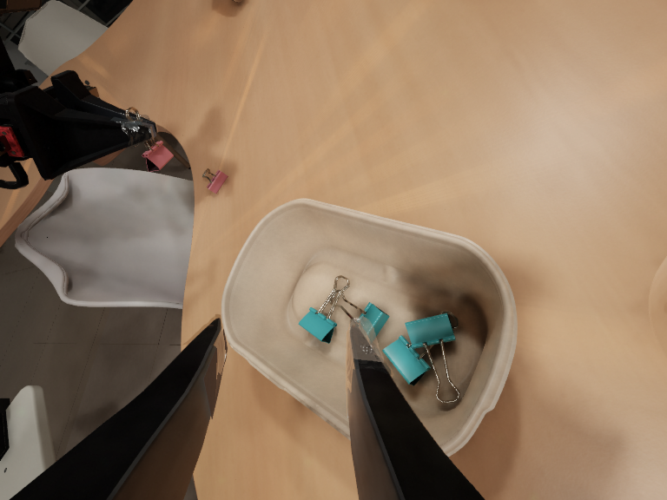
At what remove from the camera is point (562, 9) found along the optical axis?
0.817 ft

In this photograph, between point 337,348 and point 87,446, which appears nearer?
point 87,446

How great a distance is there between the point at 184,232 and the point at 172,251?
0.07 metres

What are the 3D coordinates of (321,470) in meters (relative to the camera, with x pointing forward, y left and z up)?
(0.222, 0.008, -0.143)

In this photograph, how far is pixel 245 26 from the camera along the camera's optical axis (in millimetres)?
524

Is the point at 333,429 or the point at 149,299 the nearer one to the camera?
the point at 333,429

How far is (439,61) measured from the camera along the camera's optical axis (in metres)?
0.29

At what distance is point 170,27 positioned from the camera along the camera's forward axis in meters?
0.72

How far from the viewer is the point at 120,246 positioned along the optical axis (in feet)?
1.81

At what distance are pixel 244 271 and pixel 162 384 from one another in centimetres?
18.8

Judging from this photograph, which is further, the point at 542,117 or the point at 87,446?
the point at 542,117

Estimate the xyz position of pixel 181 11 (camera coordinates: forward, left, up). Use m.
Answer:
(0.713, 0.314, 0.494)

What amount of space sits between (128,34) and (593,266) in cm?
111.5

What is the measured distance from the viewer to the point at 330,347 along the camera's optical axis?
0.25 meters

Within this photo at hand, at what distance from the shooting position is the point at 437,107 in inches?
10.92

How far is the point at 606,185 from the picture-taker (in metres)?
0.20

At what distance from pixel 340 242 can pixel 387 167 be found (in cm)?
7.6
